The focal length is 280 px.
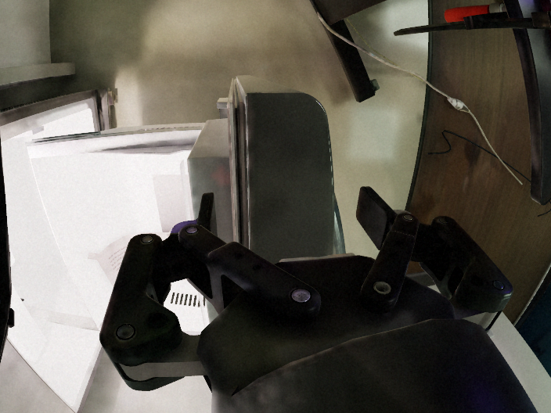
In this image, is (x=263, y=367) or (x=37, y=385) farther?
(x=37, y=385)

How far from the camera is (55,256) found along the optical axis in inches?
35.77

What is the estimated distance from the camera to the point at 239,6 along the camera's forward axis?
27.48 inches

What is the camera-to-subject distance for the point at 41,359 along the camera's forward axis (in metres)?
0.551

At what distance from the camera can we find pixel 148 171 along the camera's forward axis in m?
0.712

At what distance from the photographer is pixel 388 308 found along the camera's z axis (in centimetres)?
7.7

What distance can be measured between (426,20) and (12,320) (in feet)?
3.887

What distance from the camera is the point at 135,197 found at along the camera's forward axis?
2.455 ft

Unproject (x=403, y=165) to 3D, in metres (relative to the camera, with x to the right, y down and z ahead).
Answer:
(0.510, -0.151, 1.030)

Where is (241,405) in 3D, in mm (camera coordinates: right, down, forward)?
(-5, 37, 43)

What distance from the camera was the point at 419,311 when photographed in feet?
0.254

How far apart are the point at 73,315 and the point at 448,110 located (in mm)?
1583

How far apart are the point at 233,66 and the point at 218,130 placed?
57.9 cm

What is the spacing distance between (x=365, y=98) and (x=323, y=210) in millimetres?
734

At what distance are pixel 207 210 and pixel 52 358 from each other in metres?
0.891

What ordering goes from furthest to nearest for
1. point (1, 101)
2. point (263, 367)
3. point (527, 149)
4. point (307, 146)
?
point (527, 149) → point (1, 101) → point (307, 146) → point (263, 367)

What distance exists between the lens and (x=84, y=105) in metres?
0.639

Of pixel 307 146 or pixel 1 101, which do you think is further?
pixel 1 101

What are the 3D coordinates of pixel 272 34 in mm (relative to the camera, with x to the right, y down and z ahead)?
(6, -526, 755)

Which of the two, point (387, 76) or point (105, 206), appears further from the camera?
point (387, 76)

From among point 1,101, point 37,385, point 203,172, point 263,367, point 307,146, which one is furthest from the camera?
point 1,101

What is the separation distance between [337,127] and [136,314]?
94.1cm

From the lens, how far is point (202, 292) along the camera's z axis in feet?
0.368
